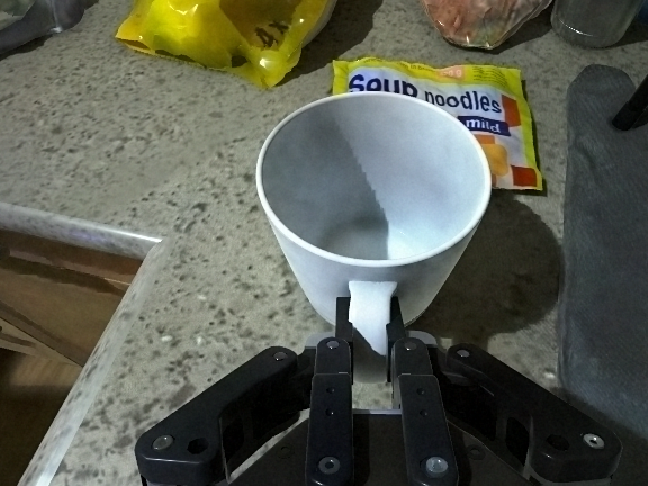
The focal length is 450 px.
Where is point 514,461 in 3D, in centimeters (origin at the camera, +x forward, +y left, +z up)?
(13.9, -6.0, -6.9)

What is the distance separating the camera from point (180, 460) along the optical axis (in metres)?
0.118

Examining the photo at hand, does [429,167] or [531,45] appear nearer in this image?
[429,167]

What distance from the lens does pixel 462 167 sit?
0.736 ft

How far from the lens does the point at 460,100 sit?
13.74 inches

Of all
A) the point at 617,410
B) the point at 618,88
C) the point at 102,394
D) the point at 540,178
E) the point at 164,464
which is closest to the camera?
the point at 164,464

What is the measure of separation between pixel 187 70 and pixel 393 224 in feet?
0.799

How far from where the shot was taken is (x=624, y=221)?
0.289 m

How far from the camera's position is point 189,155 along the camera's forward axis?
1.160 feet

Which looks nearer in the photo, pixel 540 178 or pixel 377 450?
pixel 377 450

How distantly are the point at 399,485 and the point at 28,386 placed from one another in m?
1.313

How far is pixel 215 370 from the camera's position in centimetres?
26.4

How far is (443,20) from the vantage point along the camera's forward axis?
15.74 inches

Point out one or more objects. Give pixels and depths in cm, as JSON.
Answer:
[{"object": "white mug", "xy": [366, 178], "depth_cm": 27.7}]

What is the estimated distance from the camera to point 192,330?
27.8cm

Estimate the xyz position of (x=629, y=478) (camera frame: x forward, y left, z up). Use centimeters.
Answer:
(20.3, -14.3, -11.0)

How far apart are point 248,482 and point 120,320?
20.1 cm

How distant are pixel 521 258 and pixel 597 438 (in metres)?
0.187
